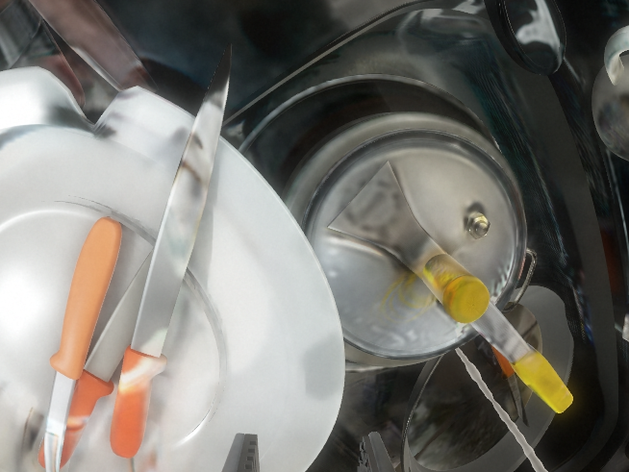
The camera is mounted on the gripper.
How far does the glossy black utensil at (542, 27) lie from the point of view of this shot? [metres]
0.140m.
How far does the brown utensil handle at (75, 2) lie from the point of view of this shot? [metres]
0.111m.
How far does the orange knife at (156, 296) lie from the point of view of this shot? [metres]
0.121m.
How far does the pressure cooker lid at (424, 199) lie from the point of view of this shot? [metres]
0.193m.
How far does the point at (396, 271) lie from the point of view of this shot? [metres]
0.202m.
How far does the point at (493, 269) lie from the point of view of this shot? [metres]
0.213m.
